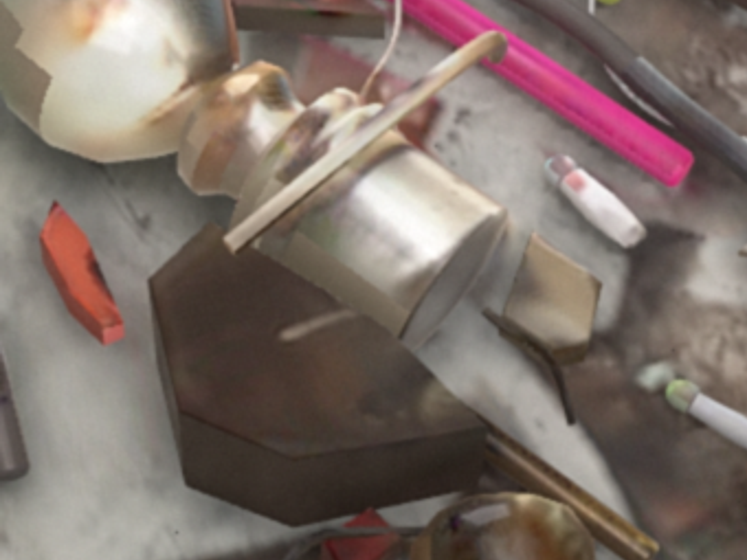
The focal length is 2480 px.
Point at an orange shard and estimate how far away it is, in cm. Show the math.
Position in the image: (77, 293)
Edge pixels: (48, 217), (110, 342)
Size in pixels = √((110 - 48)² + (342 - 217)²) = 140 px
Physical size ≈ 2.6 cm
Distance = focal length · physical size / size in pixels = 2480 · 2.6 / 140 = 46.1 cm
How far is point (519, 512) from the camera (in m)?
0.415
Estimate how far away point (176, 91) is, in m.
0.443
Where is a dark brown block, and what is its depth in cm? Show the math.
Position in the image: (368, 429)
Edge pixels: (154, 326), (436, 496)
Size in pixels = √((436 - 154)² + (496 - 326)²) = 329 px
Physical size ≈ 6.0 cm
Distance = focal length · physical size / size in pixels = 2480 · 6.0 / 329 = 45.2 cm
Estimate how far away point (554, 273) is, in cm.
46.0
